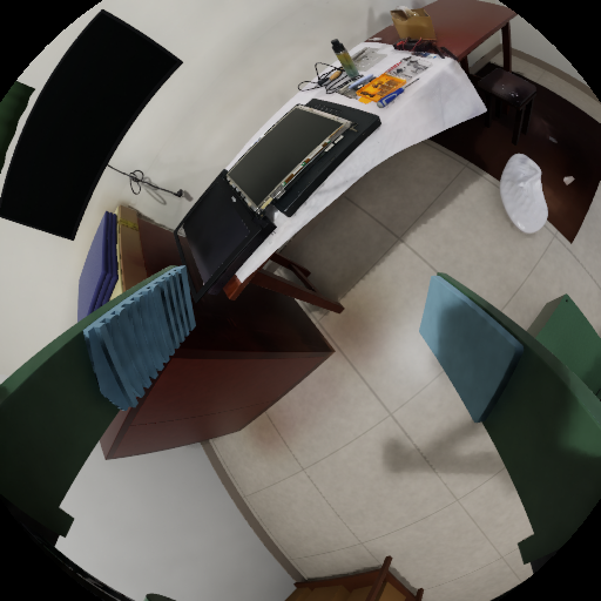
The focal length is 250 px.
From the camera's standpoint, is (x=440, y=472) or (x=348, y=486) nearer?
(x=440, y=472)

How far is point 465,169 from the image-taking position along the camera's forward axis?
0.990 m

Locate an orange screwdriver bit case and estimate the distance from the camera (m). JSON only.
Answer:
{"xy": [385, 87], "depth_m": 0.464}

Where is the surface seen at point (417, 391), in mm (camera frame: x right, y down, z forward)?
(523, 407, 975)

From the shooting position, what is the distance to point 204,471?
133.2 centimetres

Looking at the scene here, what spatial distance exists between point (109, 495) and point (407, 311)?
6.030ft

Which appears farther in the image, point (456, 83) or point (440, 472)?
point (440, 472)

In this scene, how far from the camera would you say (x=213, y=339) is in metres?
0.595

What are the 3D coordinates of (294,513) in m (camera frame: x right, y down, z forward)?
(-0.040, 1.306, 1.125)

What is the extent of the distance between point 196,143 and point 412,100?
0.711 metres

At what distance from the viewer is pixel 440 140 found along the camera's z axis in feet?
3.516

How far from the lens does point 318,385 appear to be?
122.5 centimetres

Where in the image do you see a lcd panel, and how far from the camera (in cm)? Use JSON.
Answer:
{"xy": [268, 166], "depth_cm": 56.2}

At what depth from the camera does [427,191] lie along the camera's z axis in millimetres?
1092

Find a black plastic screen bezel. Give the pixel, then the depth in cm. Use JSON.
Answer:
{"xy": [234, 197], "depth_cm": 61.2}

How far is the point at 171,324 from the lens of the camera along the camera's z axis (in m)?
0.072

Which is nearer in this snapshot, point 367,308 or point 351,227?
point 367,308

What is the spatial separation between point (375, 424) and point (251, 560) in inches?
49.61

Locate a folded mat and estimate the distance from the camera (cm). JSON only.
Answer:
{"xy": [95, 296], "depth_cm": 47.4}

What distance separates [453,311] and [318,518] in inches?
63.05

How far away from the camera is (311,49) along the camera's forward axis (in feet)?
1.971
